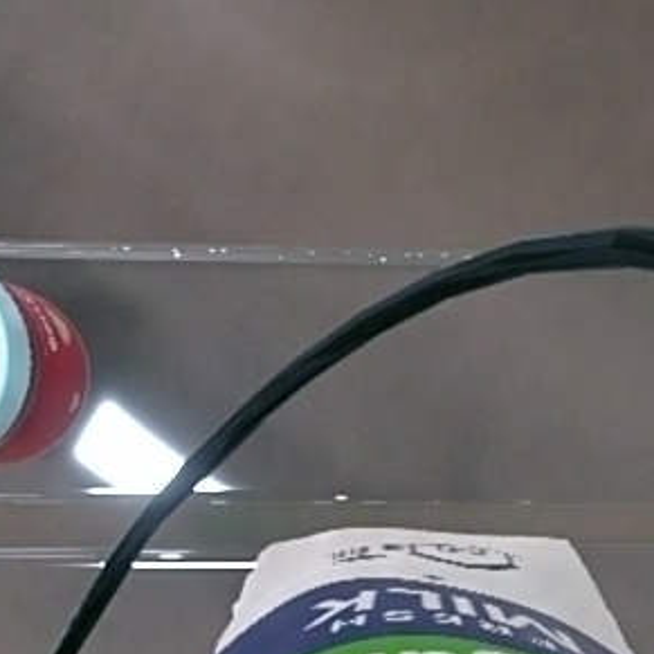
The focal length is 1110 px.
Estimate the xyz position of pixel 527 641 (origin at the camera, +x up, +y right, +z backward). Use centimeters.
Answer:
(-3.5, 2.2, -12.0)

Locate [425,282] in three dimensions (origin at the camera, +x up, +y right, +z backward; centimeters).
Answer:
(0.1, 0.3, -3.3)

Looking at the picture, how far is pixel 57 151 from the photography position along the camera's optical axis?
14.96 inches

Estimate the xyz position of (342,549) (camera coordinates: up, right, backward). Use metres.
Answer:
(-0.043, 0.003, -0.211)

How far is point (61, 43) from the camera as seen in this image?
1.258ft

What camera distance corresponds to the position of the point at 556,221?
1.222ft

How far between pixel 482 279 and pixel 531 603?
0.453 ft

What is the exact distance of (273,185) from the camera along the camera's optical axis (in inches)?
14.83

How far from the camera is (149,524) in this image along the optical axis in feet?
0.151

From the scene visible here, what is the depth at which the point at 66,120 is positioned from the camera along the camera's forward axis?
0.381 m

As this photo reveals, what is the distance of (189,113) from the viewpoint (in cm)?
38.0

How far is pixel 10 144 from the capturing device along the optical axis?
14.98 inches

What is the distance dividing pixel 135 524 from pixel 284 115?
341mm

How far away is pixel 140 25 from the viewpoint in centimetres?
38.3
